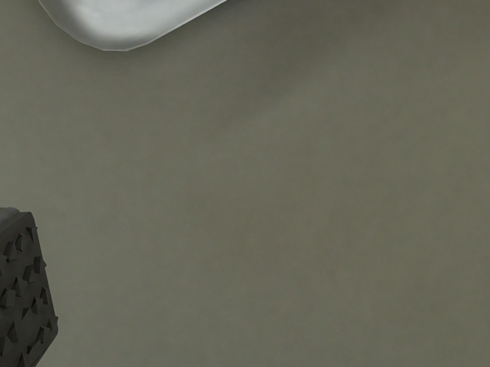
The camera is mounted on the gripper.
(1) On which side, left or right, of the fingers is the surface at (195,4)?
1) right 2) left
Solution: 2
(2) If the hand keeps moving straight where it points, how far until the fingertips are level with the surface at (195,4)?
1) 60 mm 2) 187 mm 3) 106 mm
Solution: 1
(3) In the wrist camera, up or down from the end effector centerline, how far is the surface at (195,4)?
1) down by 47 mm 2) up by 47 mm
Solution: 2
